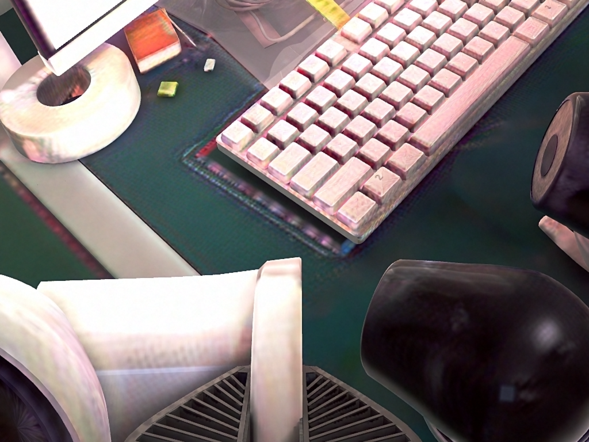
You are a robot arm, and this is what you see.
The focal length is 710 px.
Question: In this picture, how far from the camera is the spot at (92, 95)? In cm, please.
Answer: 50.3 cm

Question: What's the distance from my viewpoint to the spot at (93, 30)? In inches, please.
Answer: 18.4 in

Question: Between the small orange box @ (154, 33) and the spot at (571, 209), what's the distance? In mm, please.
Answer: 350 mm

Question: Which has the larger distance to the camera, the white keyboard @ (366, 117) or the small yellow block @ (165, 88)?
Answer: the small yellow block

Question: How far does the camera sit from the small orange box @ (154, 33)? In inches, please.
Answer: 21.5 in

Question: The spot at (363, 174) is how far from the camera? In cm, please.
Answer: 43.0 cm

